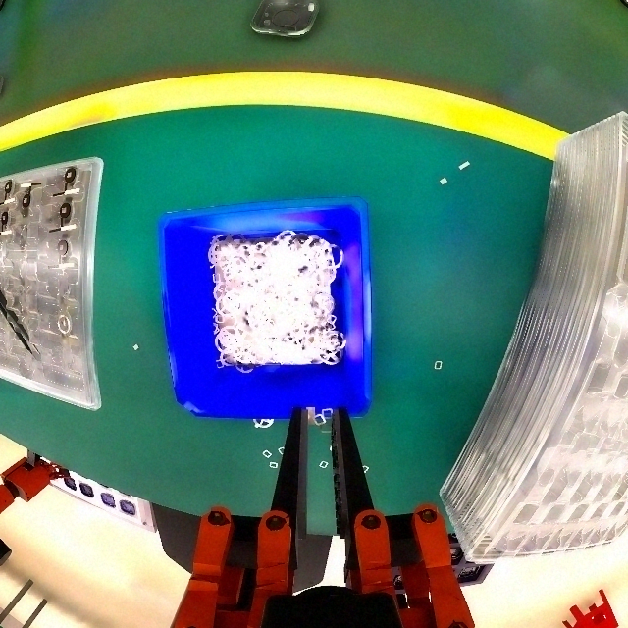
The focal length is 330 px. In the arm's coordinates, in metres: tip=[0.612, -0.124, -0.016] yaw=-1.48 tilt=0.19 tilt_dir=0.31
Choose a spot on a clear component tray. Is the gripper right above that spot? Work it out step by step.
Clear component tray: at (55, 313)
Going straight down, the gripper lands at: (322, 378)
Error right in the picture: about -0.242 m
Error up in the picture: about 0.044 m
Picture right, in the arm's axes = (cos(yaw), sin(yaw)) = (cos(-1.48), sin(-1.48)) = (0.091, -0.996)
Picture up, in the arm's axes = (-sin(yaw), cos(yaw)) = (0.996, 0.091)
Move = error right * picture right + error up * picture up = -0.242 * (0.091, -0.996) + 0.044 * (0.996, 0.091) = (0.022, 0.245) m
Target = tip + move = (0.612, -0.124) + (0.022, 0.245) = (0.634, 0.121) m
Distance to move = sqrt(0.022^2 + 0.245^2) = 0.246 m
Lined up (within 0.02 m)? 0.246 >= 0.02, so no
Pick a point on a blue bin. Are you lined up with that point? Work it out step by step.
Blue bin: at (179, 241)
Going straight down, the gripper lands at: (322, 378)
Error right in the picture: about -0.086 m
Error up in the picture: about 0.095 m
Picture right, in the arm's axes = (cos(yaw), sin(yaw)) = (cos(-1.48), sin(-1.48)) = (0.091, -0.996)
Picture up, in the arm's axes = (-sin(yaw), cos(yaw)) = (0.996, 0.091)
Move = error right * picture right + error up * picture up = -0.086 * (0.091, -0.996) + 0.095 * (0.996, 0.091) = (0.087, 0.094) m
Target = tip + move = (0.612, -0.124) + (0.087, 0.094) = (0.699, -0.030) m
Distance to move = sqrt(0.087^2 + 0.094^2) = 0.128 m
Lined up (within 0.02 m)? 0.128 >= 0.02, so no
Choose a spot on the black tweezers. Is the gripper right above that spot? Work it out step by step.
Black tweezers: at (3, 299)
Going straight down, the gripper lands at: (322, 378)
Error right in the picture: about -0.332 m
Error up in the picture: about 0.057 m
Picture right, in the arm's axes = (cos(yaw), sin(yaw)) = (cos(-1.48), sin(-1.48)) = (0.091, -0.996)
Picture up, in the arm's axes = (-sin(yaw), cos(yaw)) = (0.996, 0.091)
Move = error right * picture right + error up * picture up = -0.332 * (0.091, -0.996) + 0.057 * (0.996, 0.091) = (0.027, 0.336) m
Target = tip + move = (0.612, -0.124) + (0.027, 0.336) = (0.639, 0.212) m
Distance to move = sqrt(0.027^2 + 0.336^2) = 0.337 m
Lined up (within 0.02 m)? 0.337 >= 0.02, so no
